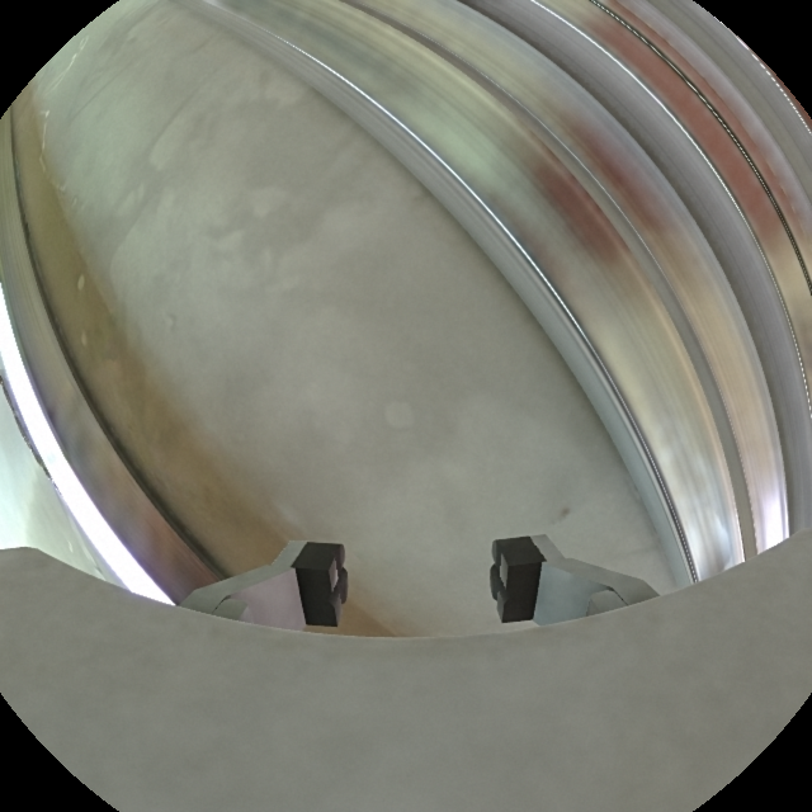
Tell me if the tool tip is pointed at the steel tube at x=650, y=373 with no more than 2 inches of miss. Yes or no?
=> No.
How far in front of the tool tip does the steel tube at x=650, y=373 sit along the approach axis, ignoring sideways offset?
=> 2.0 inches along the approach axis.
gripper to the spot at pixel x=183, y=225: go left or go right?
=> The answer is left.
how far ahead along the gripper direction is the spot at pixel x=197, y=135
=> Estimated 3.8 inches.
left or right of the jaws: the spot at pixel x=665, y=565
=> I'm going with right.
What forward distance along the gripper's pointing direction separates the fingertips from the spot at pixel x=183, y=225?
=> 4.2 inches ahead.
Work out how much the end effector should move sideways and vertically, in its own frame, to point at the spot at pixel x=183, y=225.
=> It's 6.6 inches left and 6.6 inches up in the gripper's frame.
